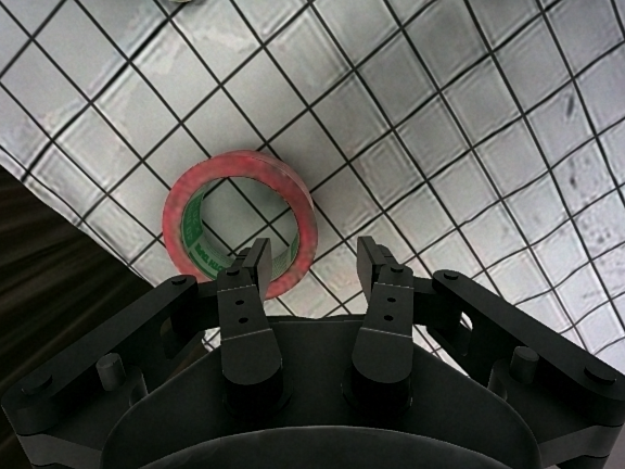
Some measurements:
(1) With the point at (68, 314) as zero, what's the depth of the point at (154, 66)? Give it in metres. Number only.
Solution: -0.143
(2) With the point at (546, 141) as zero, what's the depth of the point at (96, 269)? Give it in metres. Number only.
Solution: 0.189
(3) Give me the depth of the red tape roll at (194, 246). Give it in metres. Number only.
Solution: 0.213
